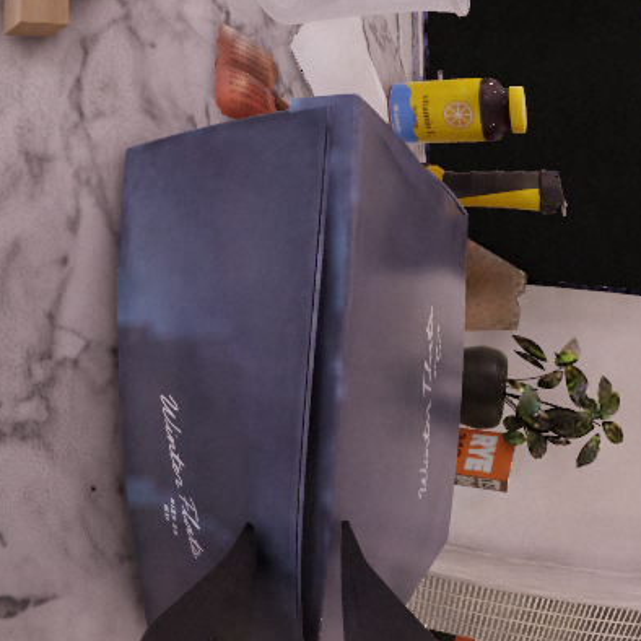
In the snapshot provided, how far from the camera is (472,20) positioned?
93.1 cm

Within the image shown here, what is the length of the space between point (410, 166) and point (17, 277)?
18.1 centimetres

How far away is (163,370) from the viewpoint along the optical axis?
0.651ft

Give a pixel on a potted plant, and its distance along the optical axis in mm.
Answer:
[484,407], 871 mm

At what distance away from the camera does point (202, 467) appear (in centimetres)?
18.5

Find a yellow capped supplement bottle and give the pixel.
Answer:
(412, 108)

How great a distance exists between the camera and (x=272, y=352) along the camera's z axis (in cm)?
16.4

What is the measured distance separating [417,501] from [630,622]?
1.295 metres

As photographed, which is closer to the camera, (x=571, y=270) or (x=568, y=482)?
(x=571, y=270)

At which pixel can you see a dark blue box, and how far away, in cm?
(246, 331), 17.1 cm

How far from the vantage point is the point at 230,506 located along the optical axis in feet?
0.575

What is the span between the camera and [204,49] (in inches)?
9.94

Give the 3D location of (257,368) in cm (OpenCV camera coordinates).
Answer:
(-2.2, 1.7, 16.7)

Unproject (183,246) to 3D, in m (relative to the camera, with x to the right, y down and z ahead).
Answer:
(-0.057, -0.031, 0.191)

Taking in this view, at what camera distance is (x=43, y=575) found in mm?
175

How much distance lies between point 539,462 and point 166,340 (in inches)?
50.16

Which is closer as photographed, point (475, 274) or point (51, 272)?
point (51, 272)

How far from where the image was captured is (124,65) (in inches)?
8.01

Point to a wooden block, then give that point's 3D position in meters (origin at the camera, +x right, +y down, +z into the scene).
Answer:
(30, 7), at (-0.116, -0.129, 0.137)

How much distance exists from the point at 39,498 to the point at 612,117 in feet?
3.749

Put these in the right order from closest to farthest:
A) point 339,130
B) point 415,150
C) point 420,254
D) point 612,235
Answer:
point 339,130
point 420,254
point 415,150
point 612,235
